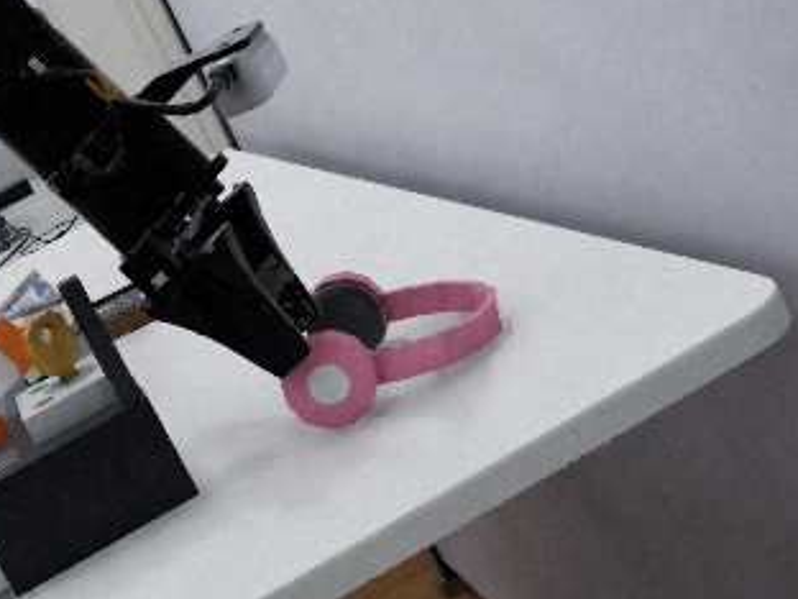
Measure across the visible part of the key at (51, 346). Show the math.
Real size ≈ 3.6 cm
Edge pixels: (35, 317), (71, 380)
Size in pixels = √((71 - 35)² + (380 - 317)²) = 73 px
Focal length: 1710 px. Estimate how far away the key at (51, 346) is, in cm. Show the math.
Depth = focal length · real size / size in pixels = 1710 · 3.6 / 73 = 84.3 cm
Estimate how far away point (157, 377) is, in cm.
108.7
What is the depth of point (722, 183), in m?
0.82
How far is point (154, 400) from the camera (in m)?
1.04
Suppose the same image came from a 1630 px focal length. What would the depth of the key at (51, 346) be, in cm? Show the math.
Depth = focal length · real size / size in pixels = 1630 · 3.6 / 73 = 80.4 cm
